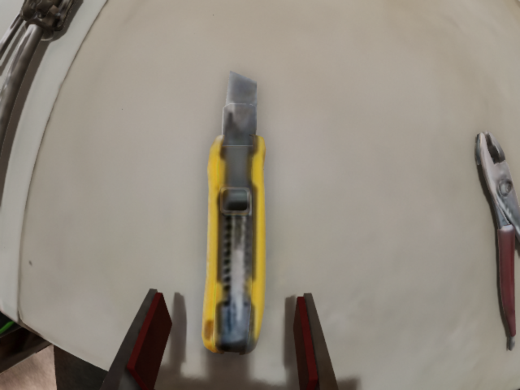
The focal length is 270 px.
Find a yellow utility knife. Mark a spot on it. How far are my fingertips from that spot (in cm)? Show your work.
Where the fingertips would meet: pixel (229, 312), depth ≈ 11.6 cm
Yellow utility knife: pixel (227, 265), depth ≈ 14.9 cm
Ahead = object depth − fingertip depth = 14.9 − 11.6 = 3.3 cm
Right of the fingertips ≈ -0.4 cm
Down from the fingertips ≈ -1.4 cm
Total distance = √(ahead² + right² + down²) = √(3.3² + (-0.4)² + (-1.4)²) = 3.6 cm
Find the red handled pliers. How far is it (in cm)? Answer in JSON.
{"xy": [507, 226], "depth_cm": 15.0}
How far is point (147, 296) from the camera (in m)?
0.107
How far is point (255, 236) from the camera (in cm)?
14.6
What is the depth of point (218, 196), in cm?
14.9
